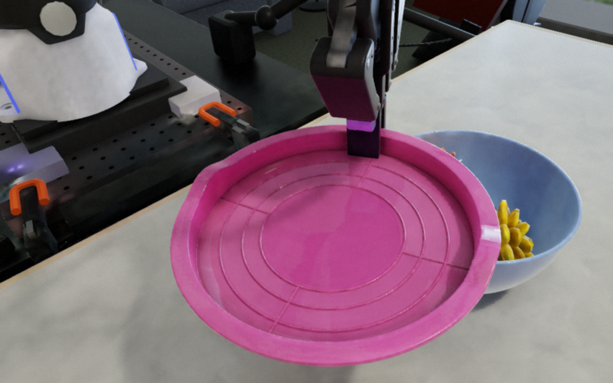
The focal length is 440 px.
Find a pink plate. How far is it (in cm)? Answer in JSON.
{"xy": [291, 210], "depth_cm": 27.1}
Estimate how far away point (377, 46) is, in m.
0.243
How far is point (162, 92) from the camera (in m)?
0.568
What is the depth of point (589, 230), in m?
0.383
